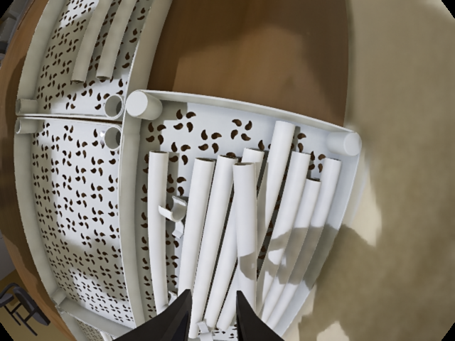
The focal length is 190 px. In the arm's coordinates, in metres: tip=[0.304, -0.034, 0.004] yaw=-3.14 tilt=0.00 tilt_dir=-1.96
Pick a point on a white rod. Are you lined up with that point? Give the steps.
White rod: at (243, 232)
Going straight down, the gripper lands at: (217, 248)
Offset right in the image: about 0.022 m
Offset up in the image: about 0.028 m
Image right, in the arm's axes = (cos(yaw), sin(yaw)) = (cos(-3.14), sin(-3.14)) = (-1.000, -0.002)
Image up, in the arm's axes = (-sin(yaw), cos(yaw)) = (0.002, -1.000)
Move = offset right * image right + offset up * image up = 0.022 * (-1.000, -0.002) + 0.028 * (0.002, -1.000) = (-0.022, -0.028) m
Target = tip + move = (0.304, -0.034) + (-0.022, -0.028) = (0.282, -0.062) m
Distance to move = sqrt((-0.022)^2 + (-0.028)^2) = 0.036 m
Lined up (within 0.02 m)? 0.036 >= 0.02, so no
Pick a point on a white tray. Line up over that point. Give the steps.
White tray: at (75, 320)
Going straight down, the gripper lands at: (217, 248)
Offset right in the image: about -0.337 m
Offset up in the image: about -0.275 m
Image right, in the arm's axes = (cos(yaw), sin(yaw)) = (cos(-3.14), sin(-3.14)) = (-1.000, -0.002)
Image up, in the arm's axes = (-sin(yaw), cos(yaw)) = (0.002, -1.000)
Move = offset right * image right + offset up * image up = -0.337 * (-1.000, -0.002) + (-0.275) * (0.002, -1.000) = (0.336, 0.276) m
Target = tip + move = (0.304, -0.034) + (0.336, 0.276) = (0.640, 0.242) m
Distance to move = sqrt(0.336^2 + 0.276^2) = 0.435 m
Already lined up (within 0.02 m)? 0.435 >= 0.02, so no
